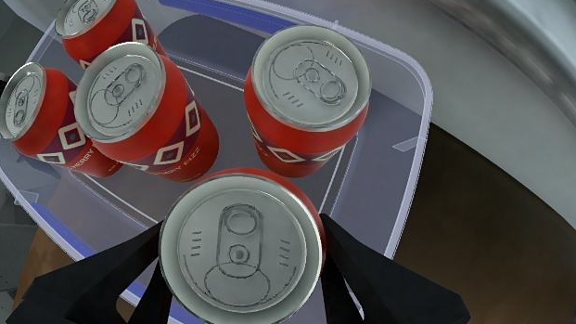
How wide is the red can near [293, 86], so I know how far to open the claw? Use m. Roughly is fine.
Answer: About 0.06 m across.
